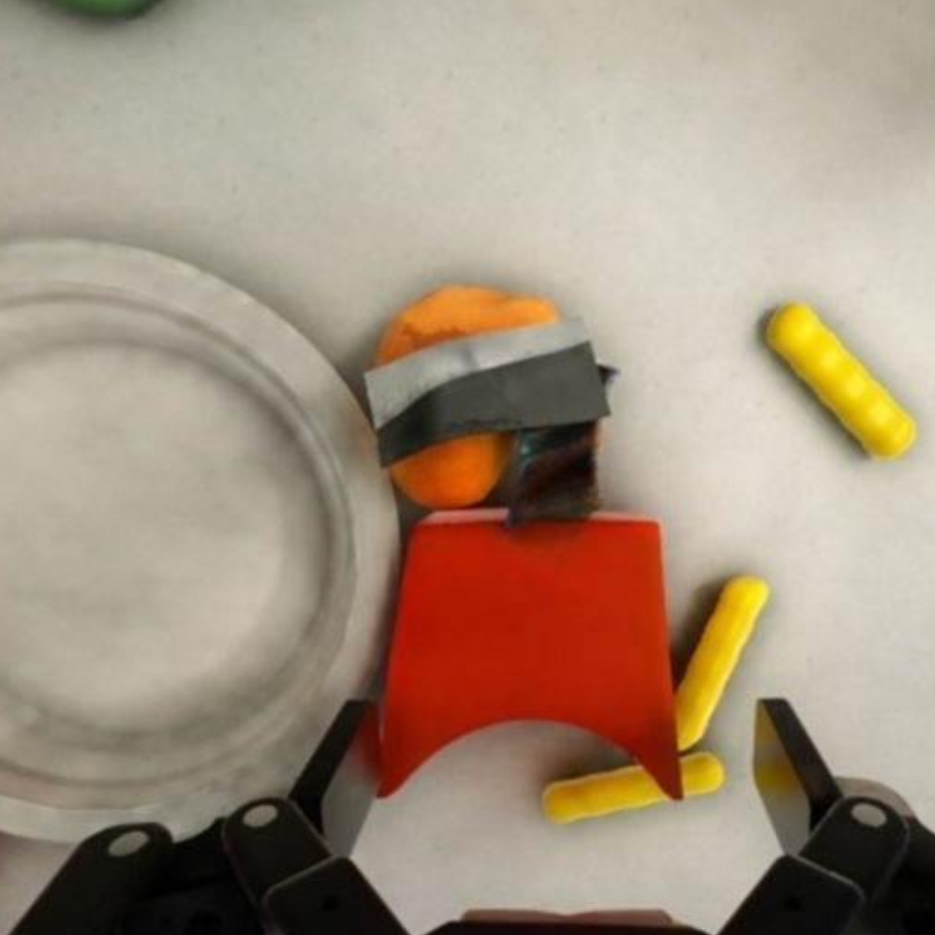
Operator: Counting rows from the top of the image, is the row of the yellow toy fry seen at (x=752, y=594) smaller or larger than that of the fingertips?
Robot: smaller
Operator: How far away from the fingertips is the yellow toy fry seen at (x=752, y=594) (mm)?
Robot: about 59 millimetres
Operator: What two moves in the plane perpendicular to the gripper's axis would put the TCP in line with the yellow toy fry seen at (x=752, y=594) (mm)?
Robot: right 51 millimetres, then up 21 millimetres
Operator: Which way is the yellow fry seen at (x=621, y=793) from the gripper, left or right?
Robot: right
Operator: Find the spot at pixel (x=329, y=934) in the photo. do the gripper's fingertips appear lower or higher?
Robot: higher
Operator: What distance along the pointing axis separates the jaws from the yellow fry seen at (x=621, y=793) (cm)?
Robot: about 1.2 centimetres
